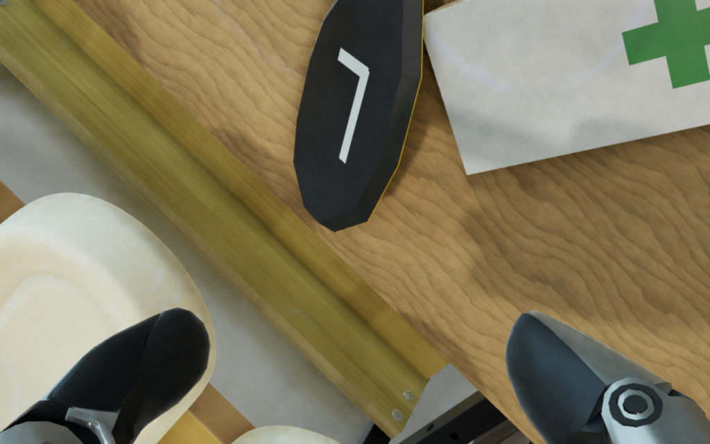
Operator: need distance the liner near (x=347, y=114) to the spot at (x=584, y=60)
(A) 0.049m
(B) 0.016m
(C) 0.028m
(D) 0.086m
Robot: D
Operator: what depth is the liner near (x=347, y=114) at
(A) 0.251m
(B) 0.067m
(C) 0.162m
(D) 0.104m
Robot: A
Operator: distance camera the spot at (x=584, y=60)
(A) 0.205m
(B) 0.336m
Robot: A
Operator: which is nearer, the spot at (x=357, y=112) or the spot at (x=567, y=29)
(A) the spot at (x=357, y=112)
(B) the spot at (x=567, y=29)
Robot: B
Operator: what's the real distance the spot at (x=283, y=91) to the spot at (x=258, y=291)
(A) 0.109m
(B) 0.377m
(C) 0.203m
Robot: B
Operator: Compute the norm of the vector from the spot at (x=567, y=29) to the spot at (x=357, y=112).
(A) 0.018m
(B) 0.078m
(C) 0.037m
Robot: B
